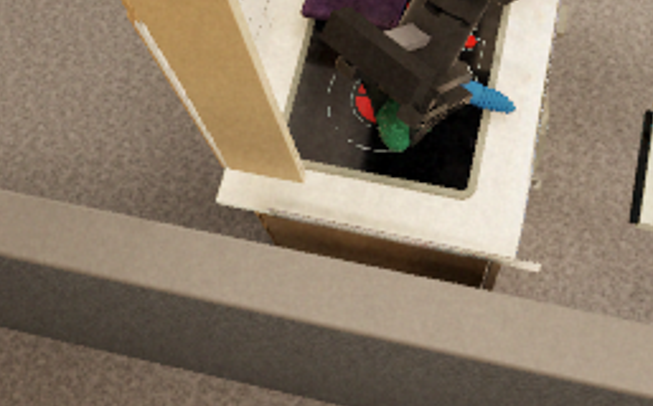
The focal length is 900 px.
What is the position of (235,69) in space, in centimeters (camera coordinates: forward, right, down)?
(61.4, -6.3, -9.2)

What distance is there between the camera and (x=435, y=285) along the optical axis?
57.1 centimetres

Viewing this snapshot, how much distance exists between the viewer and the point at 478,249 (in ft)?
2.67

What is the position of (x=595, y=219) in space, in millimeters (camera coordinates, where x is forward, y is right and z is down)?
(1458, 442, 27)

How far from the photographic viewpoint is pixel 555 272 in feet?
4.73

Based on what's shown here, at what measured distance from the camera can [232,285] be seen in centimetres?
58.5

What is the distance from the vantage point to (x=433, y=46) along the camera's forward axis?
2.347 ft

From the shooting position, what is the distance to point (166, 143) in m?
1.57

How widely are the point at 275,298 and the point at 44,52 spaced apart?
1223 mm

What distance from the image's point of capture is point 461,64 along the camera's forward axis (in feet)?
2.52

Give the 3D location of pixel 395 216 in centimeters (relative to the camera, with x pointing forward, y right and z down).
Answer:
(83.0, 6.4, 1.2)

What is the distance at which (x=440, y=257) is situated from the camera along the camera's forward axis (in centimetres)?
101.6

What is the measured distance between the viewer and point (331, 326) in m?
0.57
